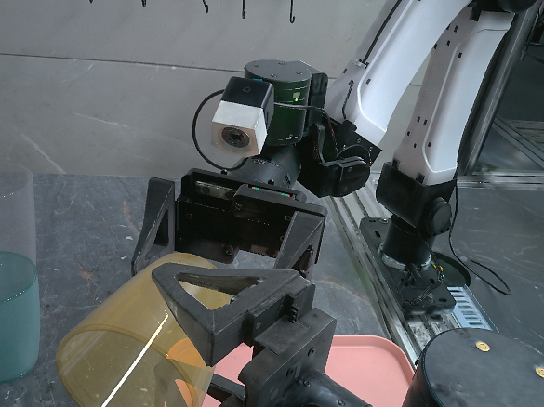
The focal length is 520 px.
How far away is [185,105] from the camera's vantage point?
2.994ft

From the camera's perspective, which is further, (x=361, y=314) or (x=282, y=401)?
(x=361, y=314)

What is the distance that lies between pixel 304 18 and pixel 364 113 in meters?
0.424

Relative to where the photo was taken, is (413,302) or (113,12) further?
(113,12)

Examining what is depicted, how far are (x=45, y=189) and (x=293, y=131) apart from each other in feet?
1.744

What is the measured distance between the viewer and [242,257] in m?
0.734

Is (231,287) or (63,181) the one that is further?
(63,181)

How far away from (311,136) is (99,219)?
0.414 metres

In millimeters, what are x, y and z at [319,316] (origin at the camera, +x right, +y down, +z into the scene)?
(25, 59, 268)

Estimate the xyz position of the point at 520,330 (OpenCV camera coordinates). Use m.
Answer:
(0.317, 0.162, 0.667)

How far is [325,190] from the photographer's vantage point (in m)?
0.501

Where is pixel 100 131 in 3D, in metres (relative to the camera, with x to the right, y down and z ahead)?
(-0.303, -0.127, 0.912)

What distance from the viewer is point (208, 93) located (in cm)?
90.7

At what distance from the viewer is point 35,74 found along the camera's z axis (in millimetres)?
844

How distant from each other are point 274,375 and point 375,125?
0.334 m

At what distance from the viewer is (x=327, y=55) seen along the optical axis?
2.951ft

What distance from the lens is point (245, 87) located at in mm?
360

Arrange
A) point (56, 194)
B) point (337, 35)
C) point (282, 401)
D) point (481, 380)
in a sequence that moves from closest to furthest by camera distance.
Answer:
1. point (481, 380)
2. point (282, 401)
3. point (56, 194)
4. point (337, 35)

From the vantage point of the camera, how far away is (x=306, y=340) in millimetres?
252

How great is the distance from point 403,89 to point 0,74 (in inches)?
25.80

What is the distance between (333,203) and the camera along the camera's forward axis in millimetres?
920

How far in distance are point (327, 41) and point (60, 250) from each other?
544 millimetres

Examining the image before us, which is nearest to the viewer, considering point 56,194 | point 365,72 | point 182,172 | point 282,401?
point 282,401
